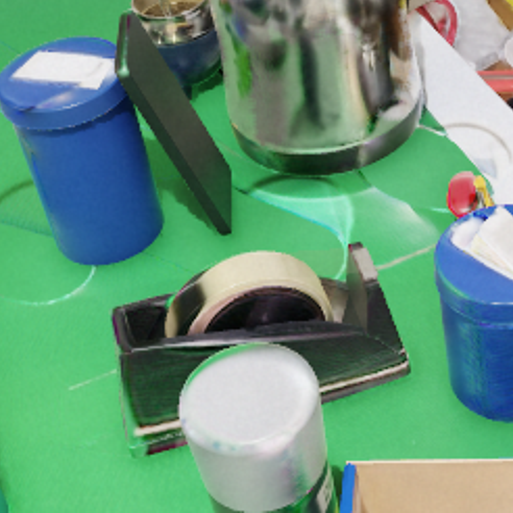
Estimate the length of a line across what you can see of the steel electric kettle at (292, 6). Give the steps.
Real size: about 14.8 cm
Edge pixels: (211, 11), (408, 1)
Size in the image = sqrt((408 - 211)^2 + (11 - 1)^2) = 197 px
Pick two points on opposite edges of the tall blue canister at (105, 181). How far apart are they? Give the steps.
Real size: about 8.1 cm
Edge pixels: (39, 200), (151, 169)
Size in the image = sqrt((151 - 39)^2 + (200 - 169)^2) = 116 px
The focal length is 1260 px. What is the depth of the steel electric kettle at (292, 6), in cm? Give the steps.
Depth = focal length * real size / size in the image = 1260 * 14.8 / 197 = 94.7 cm
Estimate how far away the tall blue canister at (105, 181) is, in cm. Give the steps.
Depth = focal length * real size / size in the image = 1260 * 8.1 / 116 = 88.0 cm
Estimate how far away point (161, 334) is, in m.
0.781
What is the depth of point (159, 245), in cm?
93.2
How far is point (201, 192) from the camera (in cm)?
90.0
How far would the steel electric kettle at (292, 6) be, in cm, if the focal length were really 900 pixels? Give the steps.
Depth = focal length * real size / size in the image = 900 * 14.8 / 197 = 67.6 cm
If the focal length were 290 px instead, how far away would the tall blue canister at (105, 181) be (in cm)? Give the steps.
Depth = focal length * real size / size in the image = 290 * 8.1 / 116 = 20.2 cm
